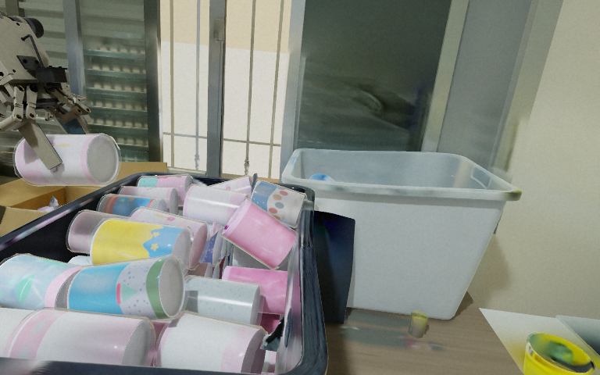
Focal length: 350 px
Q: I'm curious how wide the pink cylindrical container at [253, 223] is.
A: 7.1 cm
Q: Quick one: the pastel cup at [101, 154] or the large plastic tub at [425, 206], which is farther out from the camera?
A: The large plastic tub
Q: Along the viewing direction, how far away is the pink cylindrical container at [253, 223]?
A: 53.5 cm
